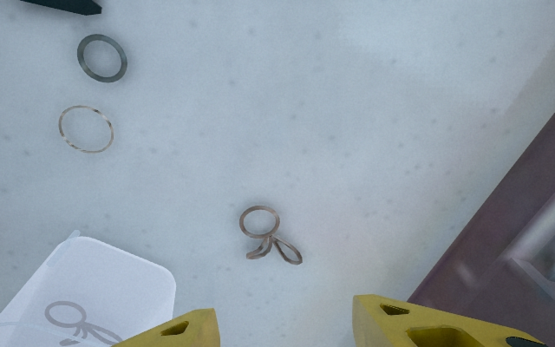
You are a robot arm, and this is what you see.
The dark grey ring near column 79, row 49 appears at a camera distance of 4.6 in.
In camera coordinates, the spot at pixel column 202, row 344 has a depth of 3.0 in.
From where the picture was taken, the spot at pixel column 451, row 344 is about 2.7 in away.
